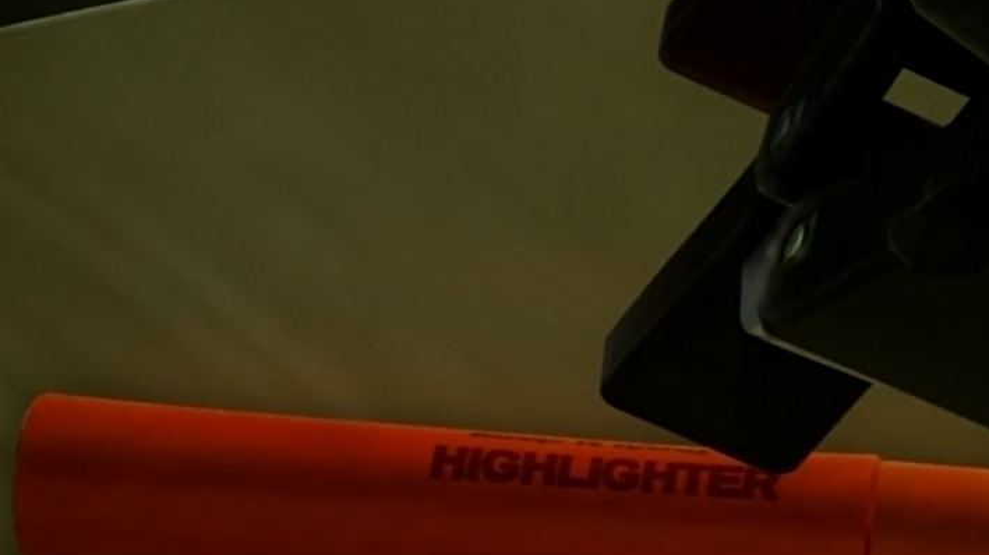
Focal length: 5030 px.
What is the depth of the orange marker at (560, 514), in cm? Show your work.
Actual size ≈ 8.8 cm
Endpoints: (14, 479), (871, 534)
Size in the image = sqrt((871 - 14)^2 + (534 - 479)^2) = 859 px
Distance = focal length * actual size / size in the image = 5030 * 8.8 / 859 = 51.5 cm
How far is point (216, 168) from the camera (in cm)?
56.8
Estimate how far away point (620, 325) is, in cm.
47.9
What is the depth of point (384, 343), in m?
0.55
